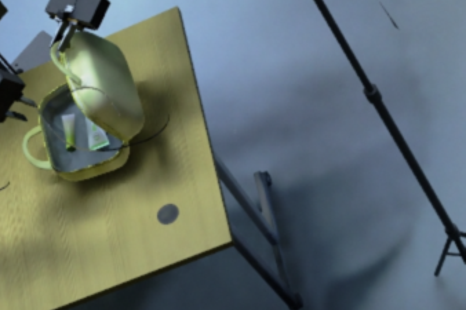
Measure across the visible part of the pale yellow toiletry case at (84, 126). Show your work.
True span ≈ 39.0 cm
Edges: (68, 180), (110, 41)
Apparent span = √((110 − 68)² + (180 − 41)²) = 145 px
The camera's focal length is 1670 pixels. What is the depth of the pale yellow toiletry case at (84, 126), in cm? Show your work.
Depth = focal length × true span / apparent span = 1670 × 39.0 / 145 = 449.2 cm
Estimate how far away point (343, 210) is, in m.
5.053
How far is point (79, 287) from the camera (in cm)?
439.1
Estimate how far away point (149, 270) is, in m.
4.320
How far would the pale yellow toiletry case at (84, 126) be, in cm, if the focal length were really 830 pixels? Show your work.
Depth = focal length × true span / apparent span = 830 × 39.0 / 145 = 223.2 cm
